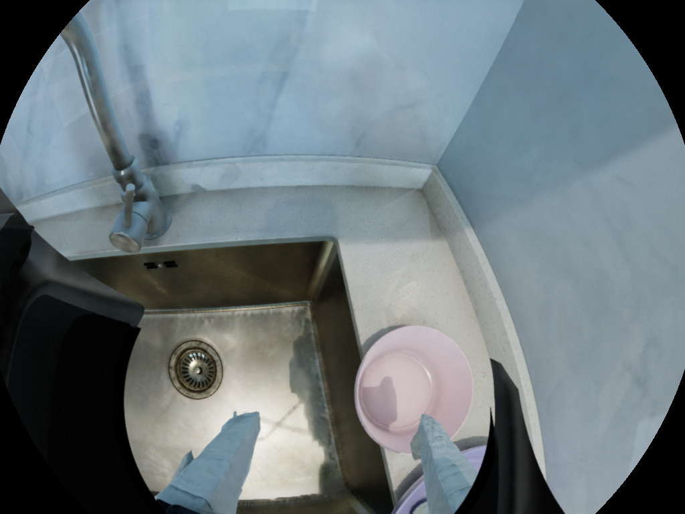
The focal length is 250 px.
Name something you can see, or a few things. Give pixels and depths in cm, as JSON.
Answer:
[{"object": "faucet handle", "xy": [120, 235], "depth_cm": 17.9}, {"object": "sink drain strainer", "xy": [193, 378], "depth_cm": 36.8}, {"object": "faucet spout pipe", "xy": [121, 154], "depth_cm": 15.8}, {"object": "pink bowl", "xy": [398, 393], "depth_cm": 22.1}]

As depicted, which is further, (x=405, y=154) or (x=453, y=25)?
(x=405, y=154)

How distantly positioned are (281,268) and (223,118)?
8.70 inches

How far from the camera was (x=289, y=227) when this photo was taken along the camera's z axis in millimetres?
301

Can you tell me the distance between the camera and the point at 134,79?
14.8 cm

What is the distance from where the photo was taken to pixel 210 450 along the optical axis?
0.245 ft

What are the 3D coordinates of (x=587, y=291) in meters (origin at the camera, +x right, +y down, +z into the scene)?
(0.230, 0.032, 0.150)

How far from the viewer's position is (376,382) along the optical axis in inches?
8.82

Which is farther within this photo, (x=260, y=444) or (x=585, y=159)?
(x=260, y=444)

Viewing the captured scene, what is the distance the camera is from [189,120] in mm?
221

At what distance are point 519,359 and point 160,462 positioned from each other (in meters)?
0.587

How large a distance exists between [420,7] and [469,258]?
1.010 feet

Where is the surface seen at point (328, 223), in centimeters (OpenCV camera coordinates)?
(-1.8, -4.3, 31.6)

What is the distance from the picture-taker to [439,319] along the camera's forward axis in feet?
0.909

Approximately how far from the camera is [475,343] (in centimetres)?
26.9

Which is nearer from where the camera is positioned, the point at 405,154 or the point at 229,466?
the point at 229,466

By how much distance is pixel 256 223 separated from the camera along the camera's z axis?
0.294 meters

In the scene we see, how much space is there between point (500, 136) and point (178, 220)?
0.420 m
